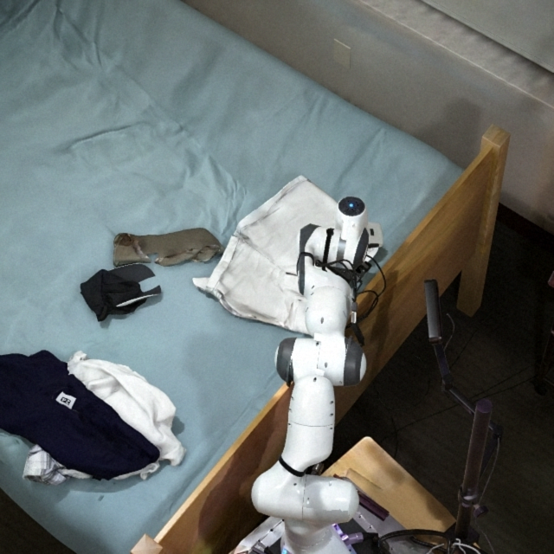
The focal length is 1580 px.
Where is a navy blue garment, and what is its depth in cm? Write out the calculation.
Position in the image: (65, 431)
Endpoints: (49, 455), (89, 390)
Apparent size = sqrt((89 - 49)^2 + (455 - 390)^2) = 76 px
Physical size ≈ 19.8 cm
Depth = focal length * physical size / apparent size = 1580 * 19.8 / 76 = 411.6 cm
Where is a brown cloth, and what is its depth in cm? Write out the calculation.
Position in the image: (200, 251)
Endpoints: (113, 251), (221, 244)
Apparent size = sqrt((221 - 113)^2 + (251 - 244)^2) = 108 px
Physical size ≈ 30.9 cm
Depth = focal length * physical size / apparent size = 1580 * 30.9 / 108 = 452.1 cm
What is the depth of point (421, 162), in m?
4.659
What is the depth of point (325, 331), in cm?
377.2
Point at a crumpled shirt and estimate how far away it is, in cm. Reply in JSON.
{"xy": [45, 468], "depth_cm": 414.0}
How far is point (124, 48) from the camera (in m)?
4.905
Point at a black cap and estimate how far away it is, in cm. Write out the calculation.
Position in the image: (101, 289)
Endpoints: (89, 308), (150, 269)
Apparent size = sqrt((150 - 89)^2 + (308 - 269)^2) = 72 px
Physical size ≈ 21.2 cm
Depth = focal length * physical size / apparent size = 1580 * 21.2 / 72 = 465.2 cm
